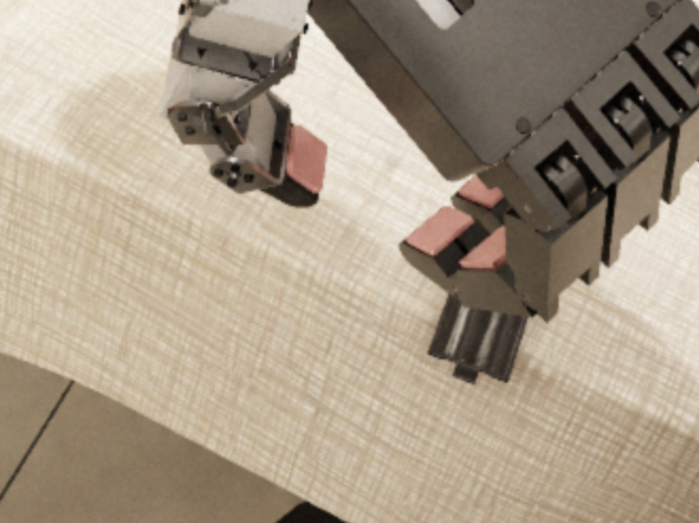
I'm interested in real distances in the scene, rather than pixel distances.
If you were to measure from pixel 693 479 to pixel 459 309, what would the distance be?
12.9cm

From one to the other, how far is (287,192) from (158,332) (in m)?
0.191

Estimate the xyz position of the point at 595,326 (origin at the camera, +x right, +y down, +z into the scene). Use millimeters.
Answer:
(110, 29, 839)

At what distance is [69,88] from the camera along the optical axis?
2.858 feet

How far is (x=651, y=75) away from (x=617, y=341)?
0.674ft

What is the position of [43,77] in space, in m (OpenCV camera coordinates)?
(-0.143, -0.086, 0.872)

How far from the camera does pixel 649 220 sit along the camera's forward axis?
71.1 cm

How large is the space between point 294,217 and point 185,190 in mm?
51

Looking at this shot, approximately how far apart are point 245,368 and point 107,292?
2.98 inches

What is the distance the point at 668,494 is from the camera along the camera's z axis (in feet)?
2.783

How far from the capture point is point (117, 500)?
159.8cm

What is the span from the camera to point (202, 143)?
0.681 m

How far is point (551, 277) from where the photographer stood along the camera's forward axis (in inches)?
26.38

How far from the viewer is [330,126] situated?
2.912ft

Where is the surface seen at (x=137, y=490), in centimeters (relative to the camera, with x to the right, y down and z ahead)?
(-18.3, 19.6, 160.8)

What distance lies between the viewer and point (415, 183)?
0.873 m

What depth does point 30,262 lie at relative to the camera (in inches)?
35.33
